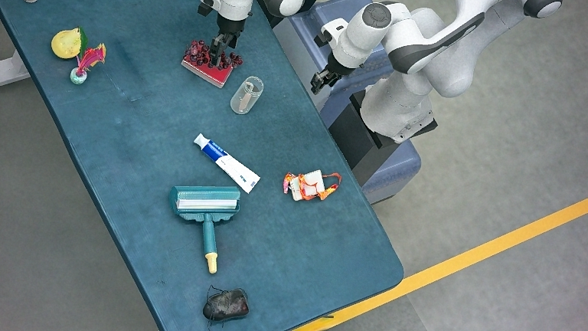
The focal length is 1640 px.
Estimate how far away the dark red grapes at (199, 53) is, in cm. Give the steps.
Physical size: about 7.3 cm
Endpoints: (197, 65), (202, 39)
Size in pixels = sqrt((202 - 197)^2 + (65 - 39)^2) = 26 px
Distance = focal length * physical size / size in pixels = 1640 * 7.3 / 26 = 460.5 cm
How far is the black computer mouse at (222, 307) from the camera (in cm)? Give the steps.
Physical size: about 11.6 cm
Endpoints: (203, 307), (248, 307)
Size in pixels = 248 - 203 = 45 px
Distance = focal length * physical size / size in pixels = 1640 * 11.6 / 45 = 422.8 cm
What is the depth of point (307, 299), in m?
4.203
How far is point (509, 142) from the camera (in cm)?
571.0
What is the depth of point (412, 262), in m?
5.314
